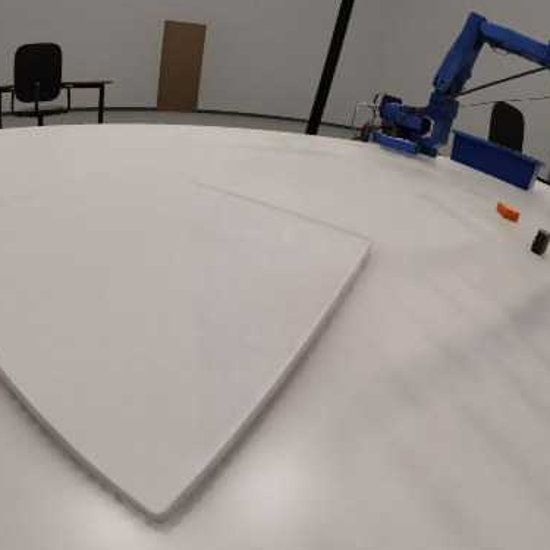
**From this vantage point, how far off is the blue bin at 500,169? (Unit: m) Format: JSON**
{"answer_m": 0.54}

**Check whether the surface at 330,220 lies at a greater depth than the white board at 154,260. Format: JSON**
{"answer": true}

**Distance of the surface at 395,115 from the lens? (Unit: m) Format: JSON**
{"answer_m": 0.50}

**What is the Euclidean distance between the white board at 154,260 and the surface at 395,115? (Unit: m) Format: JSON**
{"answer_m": 0.53}

